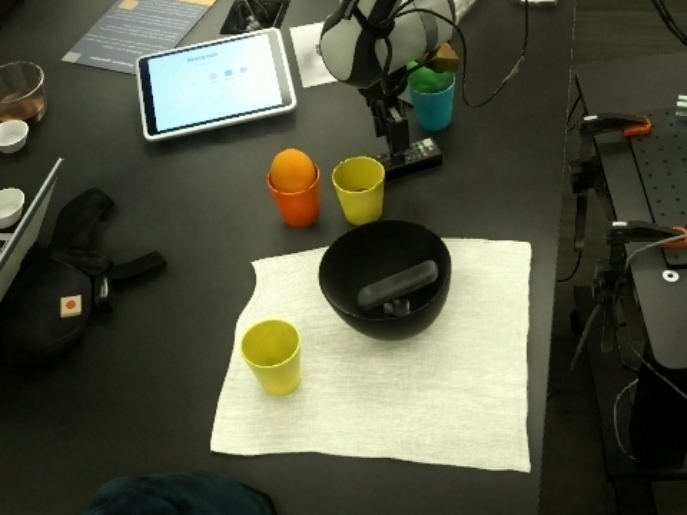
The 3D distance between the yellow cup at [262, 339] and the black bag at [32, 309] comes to 0.36 m.
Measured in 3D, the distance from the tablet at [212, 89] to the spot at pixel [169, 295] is 0.42 m.
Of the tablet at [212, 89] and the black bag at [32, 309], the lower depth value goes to the black bag.
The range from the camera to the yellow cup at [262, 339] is 1.24 m.
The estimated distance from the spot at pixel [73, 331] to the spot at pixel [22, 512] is 0.28 m.
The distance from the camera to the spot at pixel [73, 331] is 1.35 m.
